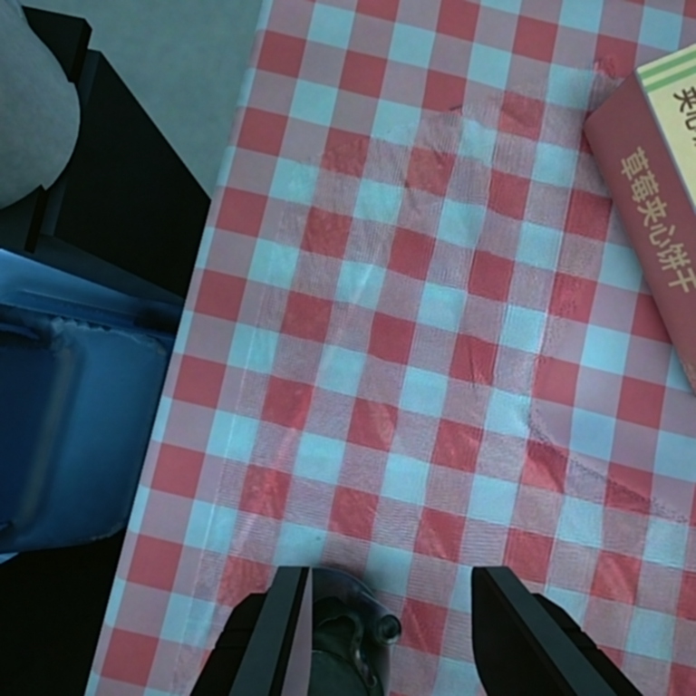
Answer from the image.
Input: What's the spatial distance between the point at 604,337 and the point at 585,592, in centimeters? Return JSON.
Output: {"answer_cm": 17}
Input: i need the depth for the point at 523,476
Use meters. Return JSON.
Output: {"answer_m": 0.26}
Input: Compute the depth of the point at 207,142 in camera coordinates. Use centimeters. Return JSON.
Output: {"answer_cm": 102}
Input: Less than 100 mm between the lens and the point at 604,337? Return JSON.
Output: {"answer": false}
